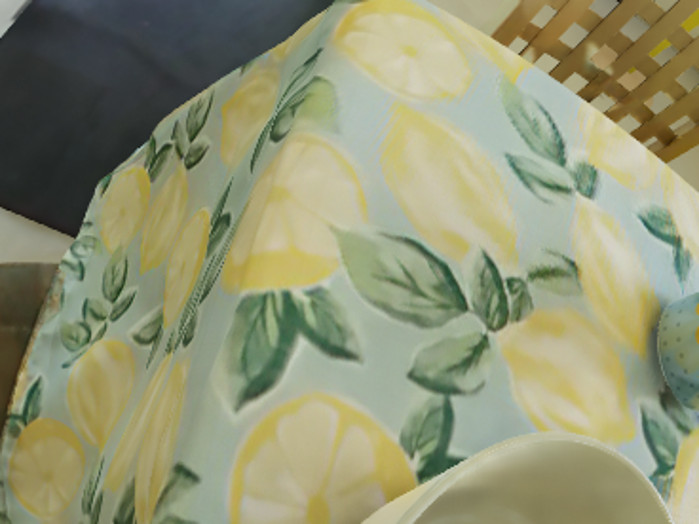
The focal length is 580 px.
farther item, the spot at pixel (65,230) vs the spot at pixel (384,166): The spot at pixel (65,230).
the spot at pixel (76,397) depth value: 382mm.
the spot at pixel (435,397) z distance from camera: 218mm.
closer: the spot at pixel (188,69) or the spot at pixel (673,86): The spot at pixel (673,86).
